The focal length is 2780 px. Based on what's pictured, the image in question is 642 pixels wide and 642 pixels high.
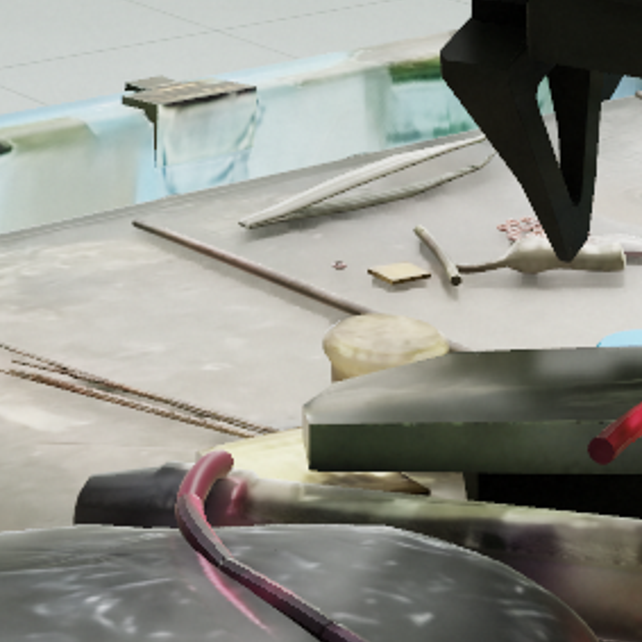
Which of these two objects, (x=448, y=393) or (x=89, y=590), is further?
(x=448, y=393)

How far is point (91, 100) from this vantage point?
112.5 cm

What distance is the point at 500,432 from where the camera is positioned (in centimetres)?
62.0

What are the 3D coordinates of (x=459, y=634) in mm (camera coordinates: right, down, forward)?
(26, 59, 531)

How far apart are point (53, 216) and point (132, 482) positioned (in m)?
0.483

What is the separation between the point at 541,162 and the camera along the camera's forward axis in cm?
71.5

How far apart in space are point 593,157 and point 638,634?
0.184m

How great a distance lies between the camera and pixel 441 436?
620 mm

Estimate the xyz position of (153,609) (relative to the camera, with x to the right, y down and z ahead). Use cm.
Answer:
(-3.2, 5.4, 52.6)

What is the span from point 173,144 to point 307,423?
508 mm

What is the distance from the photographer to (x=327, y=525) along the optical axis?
0.581 m

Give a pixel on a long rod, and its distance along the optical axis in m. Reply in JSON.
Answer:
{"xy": [248, 268], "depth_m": 0.822}

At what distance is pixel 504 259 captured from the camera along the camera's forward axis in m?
0.832

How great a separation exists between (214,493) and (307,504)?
0.068ft

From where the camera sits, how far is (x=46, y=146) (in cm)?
108.2

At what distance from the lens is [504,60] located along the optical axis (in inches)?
27.21
